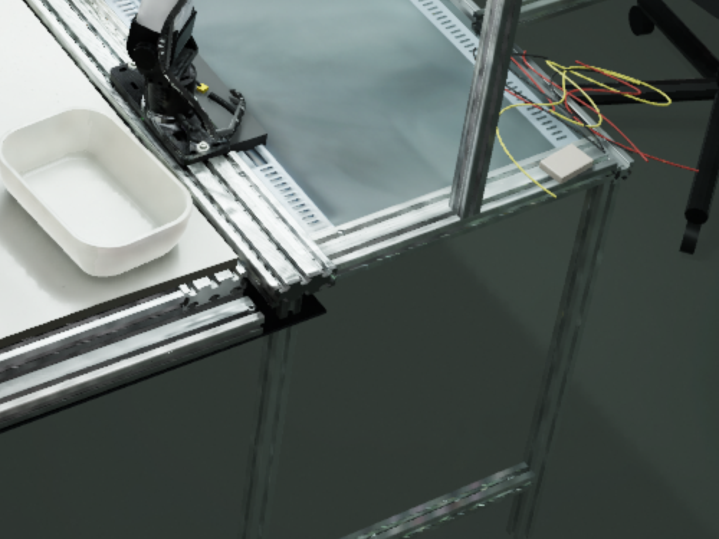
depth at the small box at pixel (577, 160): 3.32 m
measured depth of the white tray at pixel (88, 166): 3.21 m
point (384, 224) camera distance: 3.20 m
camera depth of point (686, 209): 4.34 m
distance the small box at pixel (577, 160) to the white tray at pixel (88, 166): 0.62 m
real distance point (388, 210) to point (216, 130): 0.24 m
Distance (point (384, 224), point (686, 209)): 1.25 m
